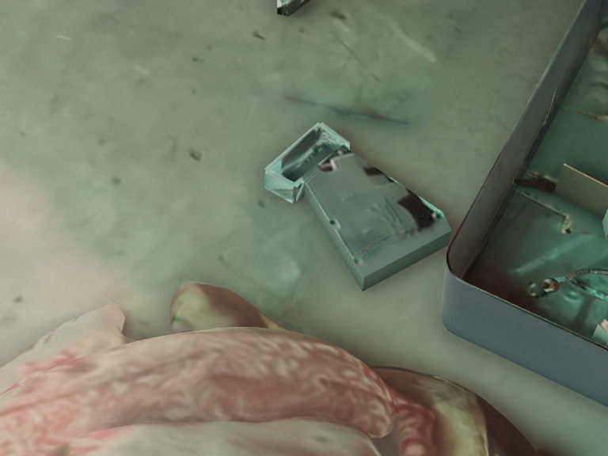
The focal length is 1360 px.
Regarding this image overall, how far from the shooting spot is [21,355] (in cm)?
59.9

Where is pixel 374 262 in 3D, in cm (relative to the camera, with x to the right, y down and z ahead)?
(3.3, 1.6, 64.1)

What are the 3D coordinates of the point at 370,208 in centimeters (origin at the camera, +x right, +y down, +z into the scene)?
(3.2, -0.9, 65.7)

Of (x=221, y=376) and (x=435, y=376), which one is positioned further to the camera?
(x=435, y=376)

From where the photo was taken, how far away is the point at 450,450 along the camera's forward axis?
0.573 meters

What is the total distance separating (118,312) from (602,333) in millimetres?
218

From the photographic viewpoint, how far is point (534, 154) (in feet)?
2.267

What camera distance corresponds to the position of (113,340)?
59.7 centimetres

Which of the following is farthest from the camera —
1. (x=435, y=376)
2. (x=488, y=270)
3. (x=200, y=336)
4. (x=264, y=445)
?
(x=488, y=270)

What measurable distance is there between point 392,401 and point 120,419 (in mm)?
117

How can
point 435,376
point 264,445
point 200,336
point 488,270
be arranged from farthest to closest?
1. point 488,270
2. point 435,376
3. point 200,336
4. point 264,445

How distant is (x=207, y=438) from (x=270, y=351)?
0.183 ft

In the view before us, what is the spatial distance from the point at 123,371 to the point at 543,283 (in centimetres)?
20.9

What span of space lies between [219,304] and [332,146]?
4.27 inches

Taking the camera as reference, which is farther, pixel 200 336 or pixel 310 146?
pixel 310 146

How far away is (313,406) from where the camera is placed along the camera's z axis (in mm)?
569

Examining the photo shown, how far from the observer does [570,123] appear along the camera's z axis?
70.2 centimetres

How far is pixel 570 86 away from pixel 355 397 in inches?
9.18

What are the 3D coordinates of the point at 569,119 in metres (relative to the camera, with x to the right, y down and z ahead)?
(0.137, -0.056, 0.703)

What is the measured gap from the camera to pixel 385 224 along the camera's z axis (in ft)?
2.141

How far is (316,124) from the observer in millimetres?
682

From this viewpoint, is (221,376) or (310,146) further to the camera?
(310,146)

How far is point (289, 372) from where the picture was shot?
0.568 m
